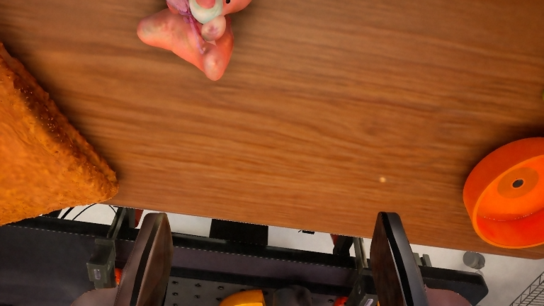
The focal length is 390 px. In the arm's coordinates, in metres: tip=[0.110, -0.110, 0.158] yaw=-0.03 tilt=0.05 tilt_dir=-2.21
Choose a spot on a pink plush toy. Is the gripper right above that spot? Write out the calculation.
Pink plush toy: at (209, 27)
Spot straight below the gripper: (277, 53)
Offset right in the image ≈ -0.034 m
Offset up in the image ≈ 0.031 m
Image right, in the arm's axes = (cos(yaw), sin(yaw)) = (cos(-0.03), sin(-0.03)) = (1.000, -0.030)
Image up, in the arm's axes = (-sin(yaw), cos(yaw)) = (0.030, 1.000)
Move = offset right × image right + offset up × image up = -0.034 × (1.000, -0.030) + 0.031 × (0.030, 1.000) = (-0.033, 0.032) m
New position = tip + move = (0.110, -0.110) + (-0.033, 0.032) = (0.077, -0.078) m
Length of the move = √((-0.033)² + 0.032²) = 0.046 m
Lined up (within 0.02 m)? 0.046 ≥ 0.02, so no
